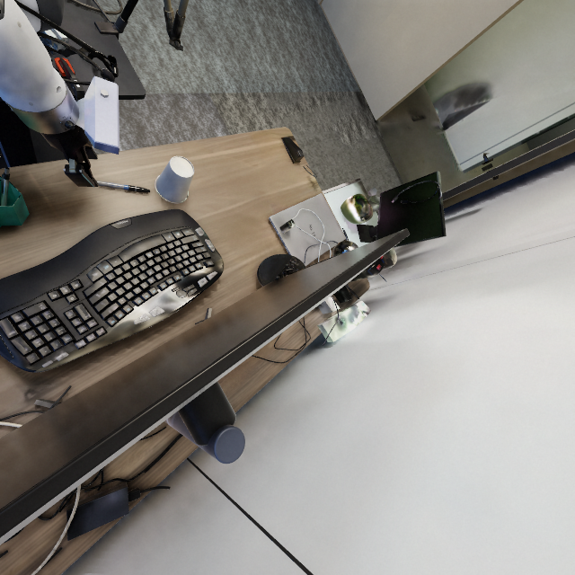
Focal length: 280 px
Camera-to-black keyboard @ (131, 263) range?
Looking through the camera, the black keyboard @ (131, 263) is about 63.9 centimetres away.
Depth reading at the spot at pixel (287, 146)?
From where the picture was taken, the spot at pixel (287, 146) is about 107.2 centimetres away.
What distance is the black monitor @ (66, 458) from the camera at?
Seen from the camera, the black monitor @ (66, 458) lies at a depth of 17.6 centimetres.
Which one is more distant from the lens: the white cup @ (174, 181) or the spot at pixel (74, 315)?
Of the two, the white cup @ (174, 181) and the spot at pixel (74, 315), the farther is the white cup @ (174, 181).
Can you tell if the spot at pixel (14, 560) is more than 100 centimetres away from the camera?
No
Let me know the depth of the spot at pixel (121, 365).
The depth of the spot at pixel (121, 365) is 62.1 centimetres.
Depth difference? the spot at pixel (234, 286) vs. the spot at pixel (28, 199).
In this image, the spot at pixel (234, 286) is behind the spot at pixel (28, 199) by roughly 23.3 centimetres.
